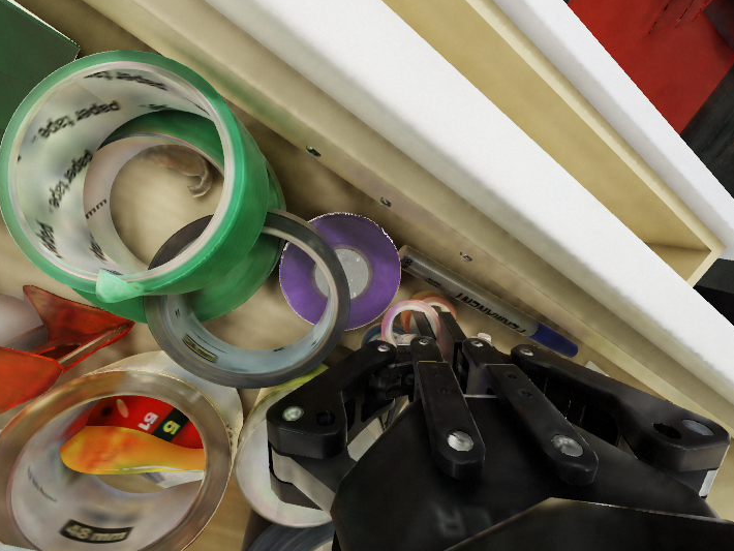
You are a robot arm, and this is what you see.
Q1. The dark grey tape roll at (165, 318) or the surface at (533, 38), which one's closer?
A1. The dark grey tape roll at (165, 318)

Q2. From this vantage point, how far off is the green tape roll at (60, 128)?
A2. 114 mm

Q3. What distance is there between the dark grey tape roll at (165, 318) and the green tape roll at (60, 128)?
A3. 85 mm

Q4. is the camera less than 40 mm away from the surface at (396, 445)
A4. No

Q5. Depth of the surface at (72, 263) from the viewer?
A5. 105 mm

Q6. How far does the surface at (202, 524) lie from the point of view of this shot?
A6. 145 mm

Q7. In this picture, how far from the camera is the surface at (694, 194)?
A7. 262 mm

Q8. please estimate depth for the surface at (252, 262)
A8. 156 mm

